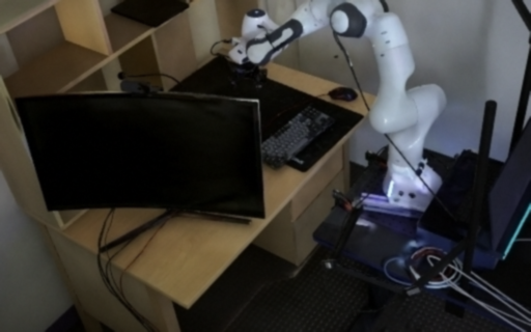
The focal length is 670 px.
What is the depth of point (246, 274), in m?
3.092
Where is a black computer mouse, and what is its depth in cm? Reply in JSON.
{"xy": [344, 95], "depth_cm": 273.5}
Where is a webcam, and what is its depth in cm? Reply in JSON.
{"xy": [137, 88], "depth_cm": 192.8}
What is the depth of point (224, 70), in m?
2.969
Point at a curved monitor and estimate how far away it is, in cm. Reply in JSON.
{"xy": [206, 146], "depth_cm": 201.1}
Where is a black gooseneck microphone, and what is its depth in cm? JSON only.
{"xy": [120, 76], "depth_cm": 257.2}
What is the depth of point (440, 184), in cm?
221.4
